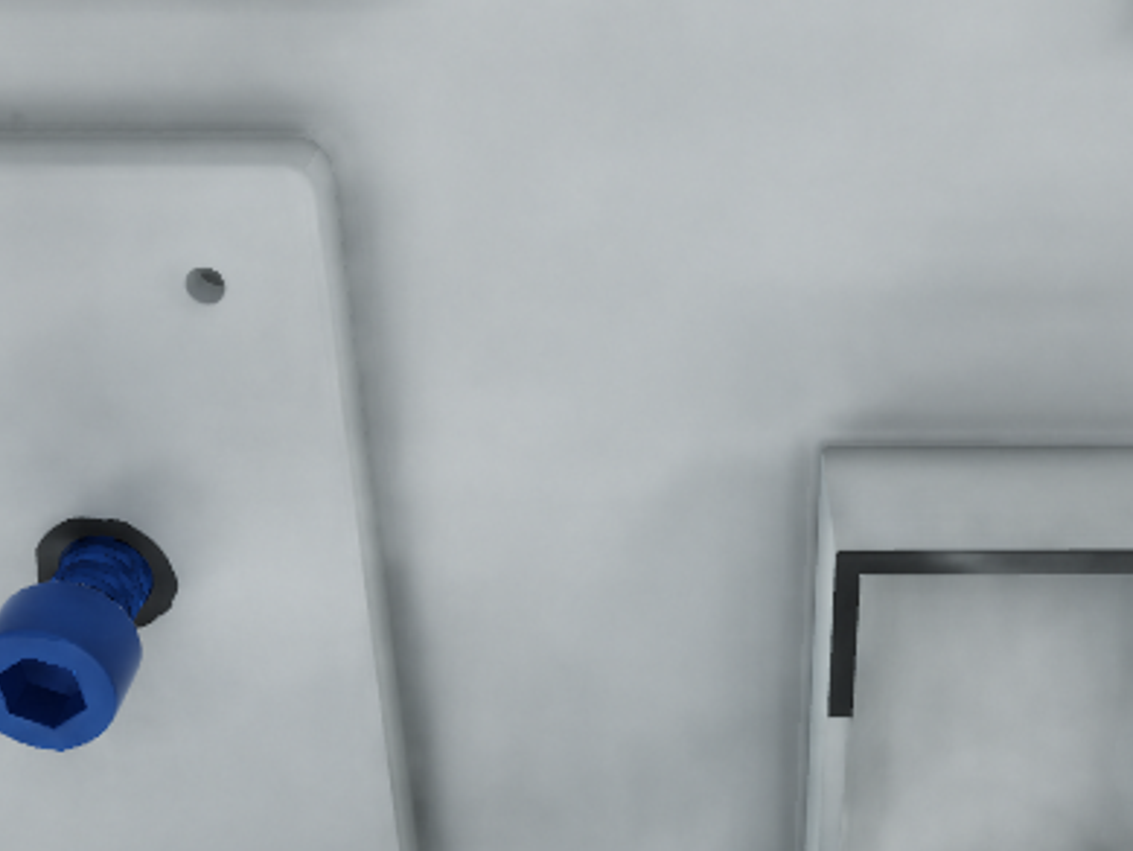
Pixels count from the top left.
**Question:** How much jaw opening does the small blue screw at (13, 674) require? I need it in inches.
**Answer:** 0.5in

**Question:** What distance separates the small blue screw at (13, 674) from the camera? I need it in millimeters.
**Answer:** 142mm

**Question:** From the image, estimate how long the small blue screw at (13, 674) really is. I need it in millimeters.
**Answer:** 21mm

